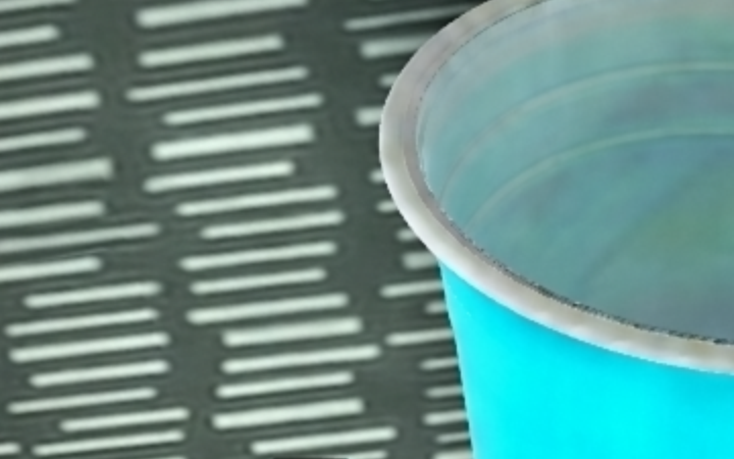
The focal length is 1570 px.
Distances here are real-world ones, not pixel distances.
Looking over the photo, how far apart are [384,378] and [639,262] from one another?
0.052m

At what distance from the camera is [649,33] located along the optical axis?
0.241m

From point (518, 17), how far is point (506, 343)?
60mm

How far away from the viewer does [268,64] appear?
0.257m

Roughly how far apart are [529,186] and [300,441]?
7.5 centimetres

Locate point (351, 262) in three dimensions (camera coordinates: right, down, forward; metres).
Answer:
(-0.003, 0.006, 0.272)

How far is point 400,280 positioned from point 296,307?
0.063 ft

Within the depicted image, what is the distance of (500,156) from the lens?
9.29 inches

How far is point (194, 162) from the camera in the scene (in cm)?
26.6

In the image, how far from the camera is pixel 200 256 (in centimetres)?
27.4

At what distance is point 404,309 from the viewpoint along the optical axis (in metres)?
0.275

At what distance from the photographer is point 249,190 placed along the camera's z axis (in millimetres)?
268

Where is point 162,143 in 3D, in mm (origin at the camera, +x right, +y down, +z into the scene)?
(-34, -14, 265)

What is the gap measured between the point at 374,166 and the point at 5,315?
0.073 m

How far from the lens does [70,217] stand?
0.273m

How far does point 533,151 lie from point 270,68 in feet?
0.152

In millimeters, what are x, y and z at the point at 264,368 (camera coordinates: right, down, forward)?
(-18, 25, 284)

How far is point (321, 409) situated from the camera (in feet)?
0.940
